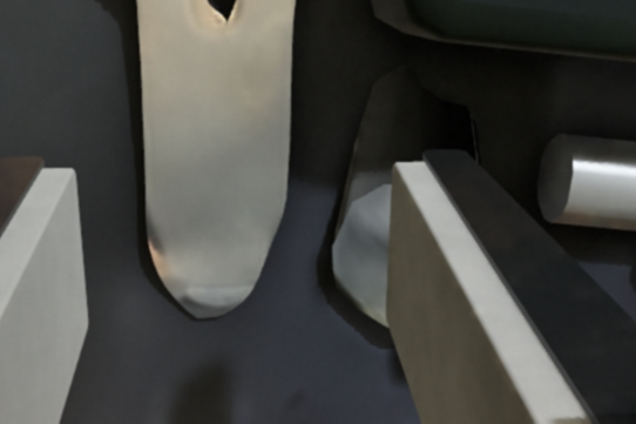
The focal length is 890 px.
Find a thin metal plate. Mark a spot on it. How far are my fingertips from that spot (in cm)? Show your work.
Where the fingertips would meet: at (236, 244), depth ≈ 8.9 cm
Thin metal plate: at (207, 261), depth ≈ 13.9 cm
Ahead = object depth - fingertip depth = 13.9 - 8.9 = 5.0 cm
Right of the fingertips ≈ -0.7 cm
Down from the fingertips ≈ 0.6 cm
Distance = sqrt(ahead^2 + right^2 + down^2) = sqrt(5.0^2 + (-0.7)^2 + 0.6^2) = 5.1 cm
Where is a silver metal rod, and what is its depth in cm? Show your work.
Pixel: (618, 173)
Opposite edges: (595, 226), (604, 138)
Span in the image = sqrt((604 - 595)^2 + (226 - 138)^2) = 88 px
Real span ≈ 1.3 cm
Distance = focal length * real span / span in the image = 890 * 1.3 / 88 = 13.1 cm
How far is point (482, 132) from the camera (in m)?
0.142
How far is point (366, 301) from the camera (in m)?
0.140
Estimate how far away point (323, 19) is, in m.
0.136
